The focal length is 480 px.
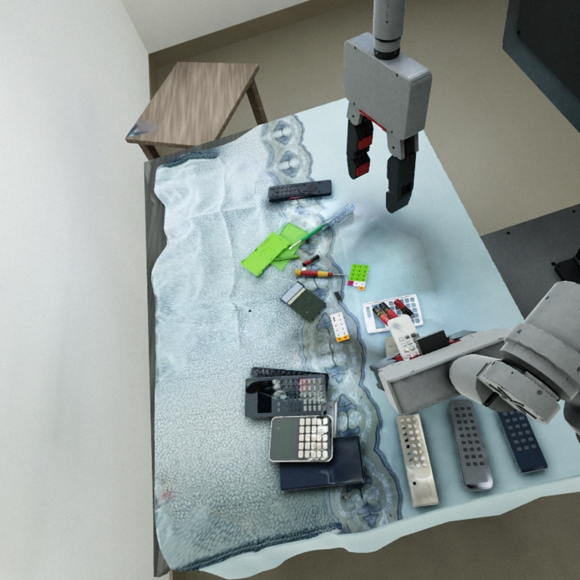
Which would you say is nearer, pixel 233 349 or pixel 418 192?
pixel 233 349

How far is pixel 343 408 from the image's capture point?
3.014 feet

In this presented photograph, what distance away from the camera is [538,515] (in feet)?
4.555

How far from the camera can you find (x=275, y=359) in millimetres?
1004

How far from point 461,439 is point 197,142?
1.134 m

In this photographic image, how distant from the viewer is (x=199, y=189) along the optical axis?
1.310 meters

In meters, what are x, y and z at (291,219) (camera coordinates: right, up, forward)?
(0.005, 0.175, 1.192)

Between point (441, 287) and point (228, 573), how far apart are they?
27.35 inches

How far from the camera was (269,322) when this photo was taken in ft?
3.457

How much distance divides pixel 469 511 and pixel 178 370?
0.630m

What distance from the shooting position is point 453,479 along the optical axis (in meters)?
0.815

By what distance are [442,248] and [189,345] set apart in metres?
0.596

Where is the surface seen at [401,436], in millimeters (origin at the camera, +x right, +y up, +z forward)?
(198, -259, 854)

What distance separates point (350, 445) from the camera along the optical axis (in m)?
0.865

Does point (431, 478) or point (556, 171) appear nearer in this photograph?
point (431, 478)

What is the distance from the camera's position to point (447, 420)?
0.867 m

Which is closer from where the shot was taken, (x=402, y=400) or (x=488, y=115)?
(x=402, y=400)
